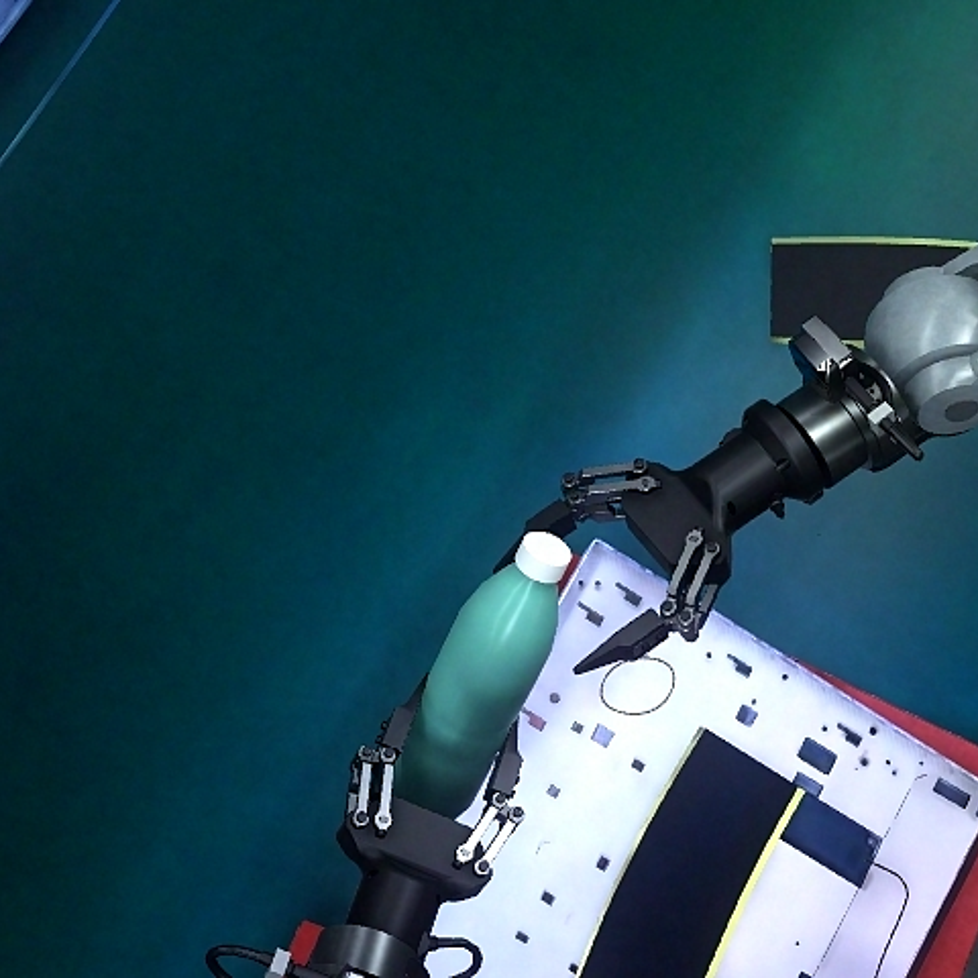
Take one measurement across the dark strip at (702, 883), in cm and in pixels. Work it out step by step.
Actual span ~ 8.8 cm
Opposite edges: (631, 848), (745, 904)
Span in pixels = sqrt((745 - 631)**2 + (904 - 848)**2) = 127 px
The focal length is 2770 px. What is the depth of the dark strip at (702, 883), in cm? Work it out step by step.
Distance = focal length * actual span / span in pixels = 2770 * 8.8 / 127 = 191.9 cm
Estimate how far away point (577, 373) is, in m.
2.02
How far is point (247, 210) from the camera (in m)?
1.99
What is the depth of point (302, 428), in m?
1.96
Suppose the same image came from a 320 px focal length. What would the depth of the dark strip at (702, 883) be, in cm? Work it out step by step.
Distance = focal length * actual span / span in pixels = 320 * 8.8 / 127 = 22.2 cm
